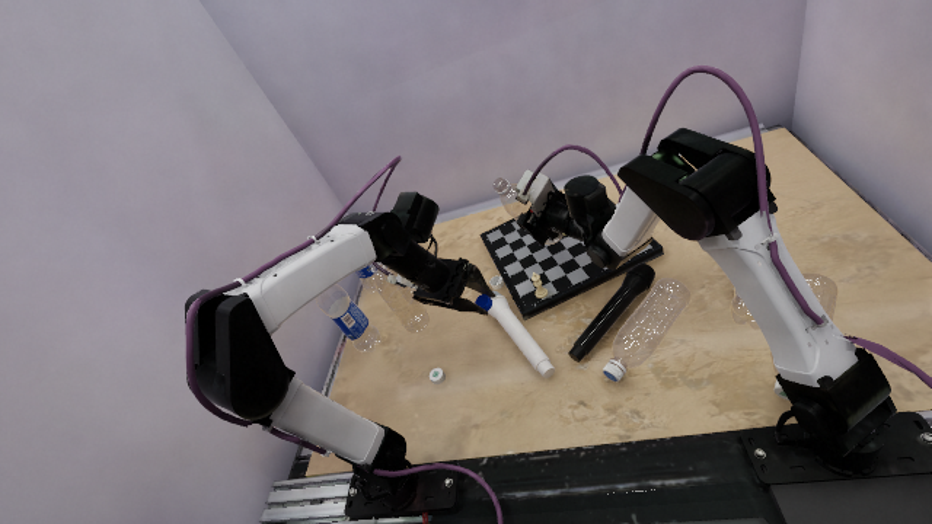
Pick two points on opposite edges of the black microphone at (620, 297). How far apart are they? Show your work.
Real size: about 23.3 cm
Edges: (568, 355), (650, 266)
Size in pixels = sqrt((650 - 568)^2 + (355 - 266)^2) = 121 px
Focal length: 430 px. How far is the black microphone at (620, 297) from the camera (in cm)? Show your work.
Depth = focal length * real size / size in pixels = 430 * 23.3 / 121 = 82.8 cm
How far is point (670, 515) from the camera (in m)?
0.557
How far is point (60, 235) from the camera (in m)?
0.591
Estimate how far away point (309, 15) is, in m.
0.951
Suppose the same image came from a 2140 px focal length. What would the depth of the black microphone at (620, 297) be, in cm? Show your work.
Depth = focal length * real size / size in pixels = 2140 * 23.3 / 121 = 412.1 cm
